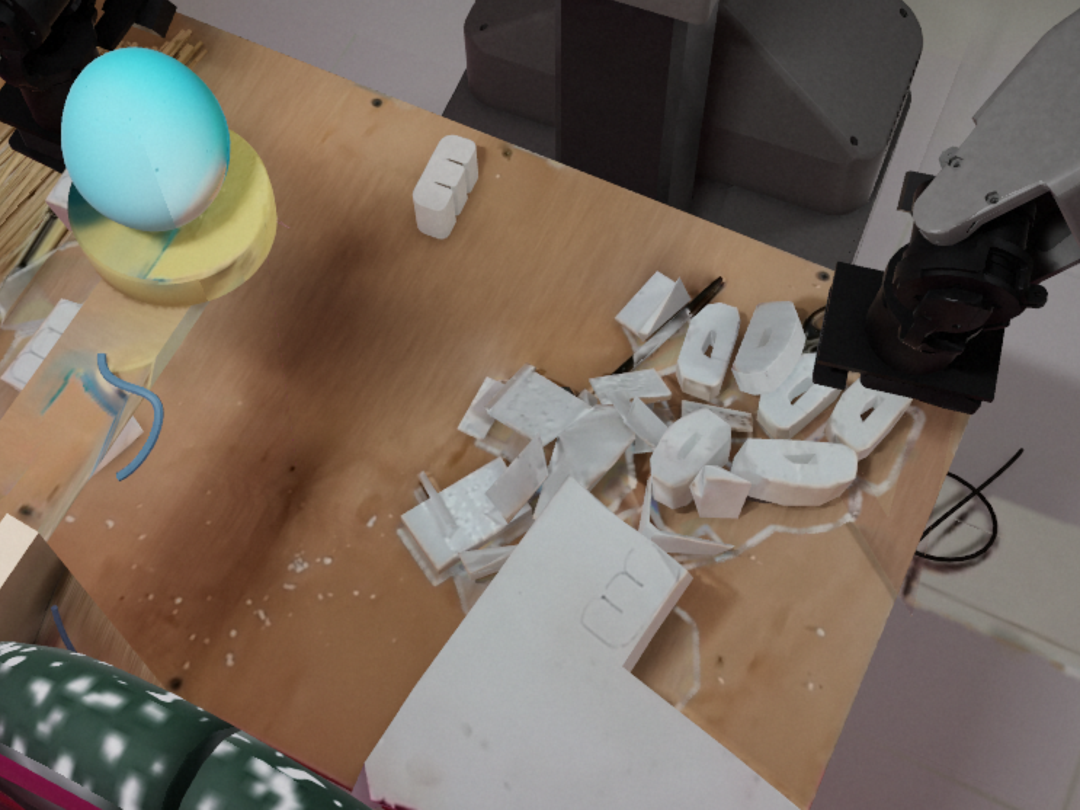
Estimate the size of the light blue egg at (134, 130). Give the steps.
True size ≈ 8.7 cm
Endpoints: (79, 75), (209, 205)
Size in pixels = √((209 − 79)² + (205 − 75)²) = 184 px
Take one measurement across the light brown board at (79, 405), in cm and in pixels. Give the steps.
True size ≈ 5.6 cm
Endpoints: (33, 373), (120, 434)
Size in pixels = √((120 − 33)² + (434 − 373)²) = 106 px
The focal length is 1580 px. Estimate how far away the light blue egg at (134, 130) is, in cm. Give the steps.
Depth = focal length × true size / size in pixels = 1580 × 8.7 / 184 = 74.7 cm
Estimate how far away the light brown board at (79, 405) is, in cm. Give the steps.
Depth = focal length × true size / size in pixels = 1580 × 5.6 / 106 = 83.5 cm
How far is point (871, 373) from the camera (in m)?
0.923
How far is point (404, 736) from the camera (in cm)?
102.2
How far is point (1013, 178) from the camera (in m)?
0.768
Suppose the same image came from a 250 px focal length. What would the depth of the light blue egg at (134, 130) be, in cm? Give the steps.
Depth = focal length × true size / size in pixels = 250 × 8.7 / 184 = 11.8 cm
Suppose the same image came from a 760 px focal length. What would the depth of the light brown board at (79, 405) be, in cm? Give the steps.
Depth = focal length × true size / size in pixels = 760 × 5.6 / 106 = 40.2 cm
